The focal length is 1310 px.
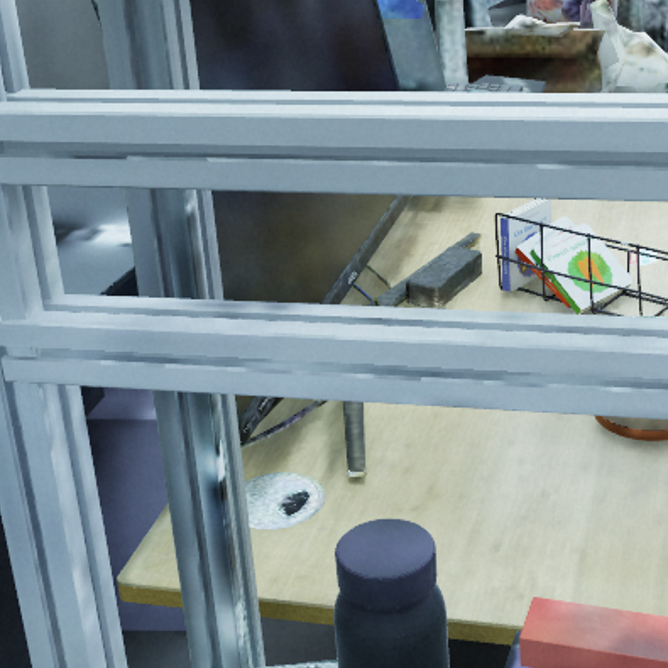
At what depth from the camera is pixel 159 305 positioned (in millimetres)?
687

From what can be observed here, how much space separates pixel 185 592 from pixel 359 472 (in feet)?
1.018

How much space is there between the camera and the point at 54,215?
84.22 inches

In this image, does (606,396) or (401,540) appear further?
(401,540)

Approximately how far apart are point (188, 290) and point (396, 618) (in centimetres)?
26.0

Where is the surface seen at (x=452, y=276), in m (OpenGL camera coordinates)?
(0.149, 0.072, -1.643)

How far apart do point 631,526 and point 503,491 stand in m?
0.130

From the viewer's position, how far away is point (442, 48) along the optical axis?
3400 mm

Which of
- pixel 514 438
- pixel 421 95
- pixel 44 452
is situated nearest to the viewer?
pixel 421 95

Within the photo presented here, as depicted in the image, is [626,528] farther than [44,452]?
Yes

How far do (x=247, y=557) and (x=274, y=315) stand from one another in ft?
1.347

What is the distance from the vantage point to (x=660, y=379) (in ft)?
1.995

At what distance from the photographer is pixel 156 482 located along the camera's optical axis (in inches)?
85.38

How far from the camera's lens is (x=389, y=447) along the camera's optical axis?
1.350m

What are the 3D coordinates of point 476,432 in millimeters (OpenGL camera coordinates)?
(147, -101, -1362)

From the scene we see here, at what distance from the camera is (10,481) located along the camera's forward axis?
73.8 cm

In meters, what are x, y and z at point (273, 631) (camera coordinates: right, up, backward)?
(-0.102, -0.504, -2.286)

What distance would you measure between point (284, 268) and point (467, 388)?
76.2cm

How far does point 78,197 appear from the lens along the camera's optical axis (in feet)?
7.251

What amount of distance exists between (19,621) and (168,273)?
3.973 feet

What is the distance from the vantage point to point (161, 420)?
0.955m

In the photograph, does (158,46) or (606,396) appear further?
(158,46)

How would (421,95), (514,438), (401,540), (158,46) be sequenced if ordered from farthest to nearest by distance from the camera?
1. (514,438)
2. (401,540)
3. (158,46)
4. (421,95)
